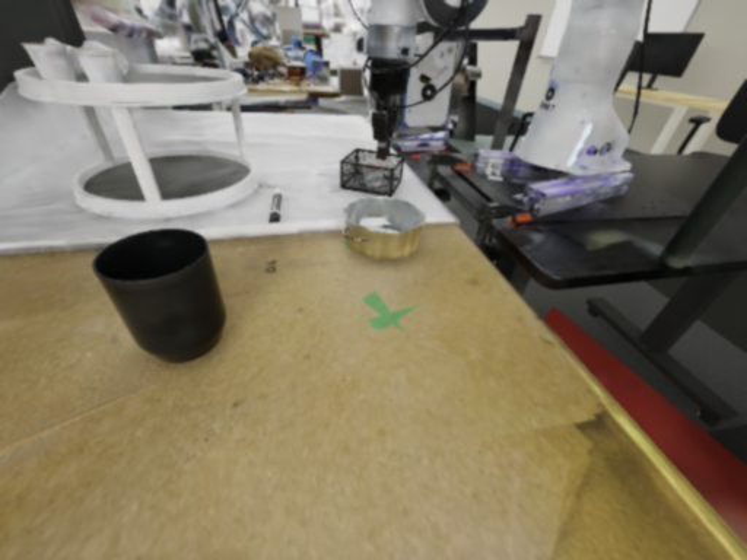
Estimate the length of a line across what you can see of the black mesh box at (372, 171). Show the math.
True size ≈ 13.4 cm
Edge pixels: (340, 167), (402, 176)
Size in pixels = √((402 − 340)² + (176 − 167)²) = 63 px
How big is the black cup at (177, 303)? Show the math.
True size ≈ 12.5 cm
Edge pixels: (137, 233), (207, 353)
Size in pixels = √((207 − 137)² + (353 − 233)²) = 139 px
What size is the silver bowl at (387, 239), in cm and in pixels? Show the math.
True size ≈ 10.5 cm
Edge pixels: (346, 224), (420, 232)
Size in pixels = √((420 − 346)² + (232 − 224)²) = 74 px
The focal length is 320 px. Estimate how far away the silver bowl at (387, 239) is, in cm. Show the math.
Depth = focal length × true size ÷ size in pixels = 320 × 10.5 ÷ 74 = 45.4 cm
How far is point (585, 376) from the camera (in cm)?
32.4
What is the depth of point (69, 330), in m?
0.326
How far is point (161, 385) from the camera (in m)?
0.284
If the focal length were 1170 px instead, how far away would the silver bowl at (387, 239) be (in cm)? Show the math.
Depth = focal length × true size ÷ size in pixels = 1170 × 10.5 ÷ 74 = 166.0 cm
